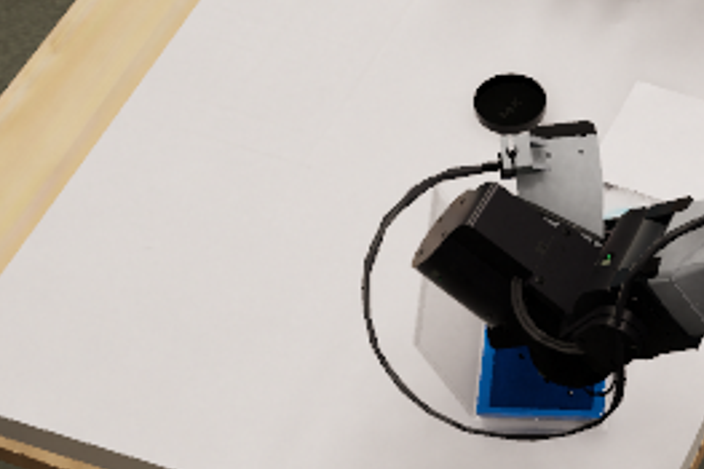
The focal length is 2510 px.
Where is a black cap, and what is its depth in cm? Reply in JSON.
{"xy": [515, 108], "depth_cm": 183.4}
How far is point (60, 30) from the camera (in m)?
1.905
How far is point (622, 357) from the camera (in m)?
1.381
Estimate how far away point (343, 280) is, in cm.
173.5
